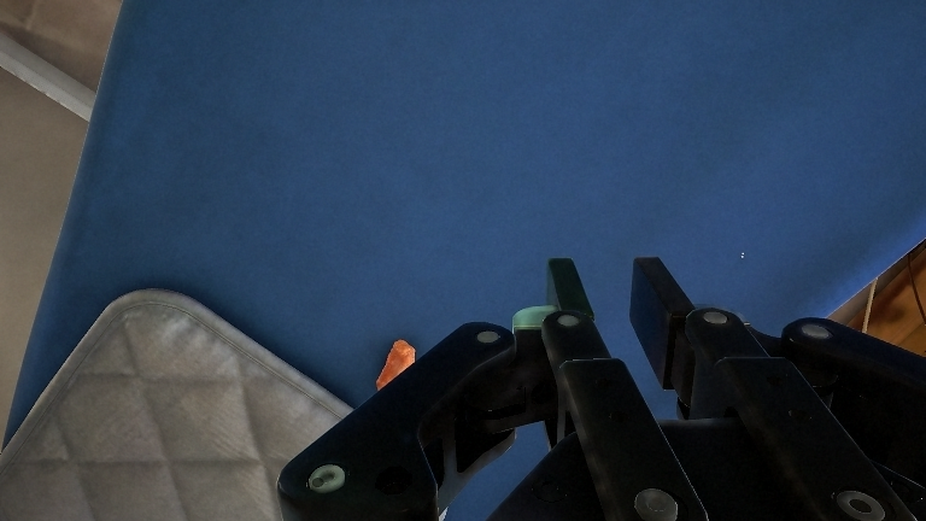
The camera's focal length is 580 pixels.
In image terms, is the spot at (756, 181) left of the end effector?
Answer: No
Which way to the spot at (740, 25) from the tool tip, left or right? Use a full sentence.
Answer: Aligning the TCP with the spot at (740, 25) requires a shift to the right.
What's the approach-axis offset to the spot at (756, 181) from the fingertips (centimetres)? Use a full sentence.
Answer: Ignoring sideways offset, the spot at (756, 181) is ahead of the fingertips along the gripper's axis by 9.6cm.
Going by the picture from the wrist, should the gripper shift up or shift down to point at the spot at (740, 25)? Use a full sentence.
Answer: From the wrist cam's viewpoint, getting the tool on the spot at (740, 25) means going up.
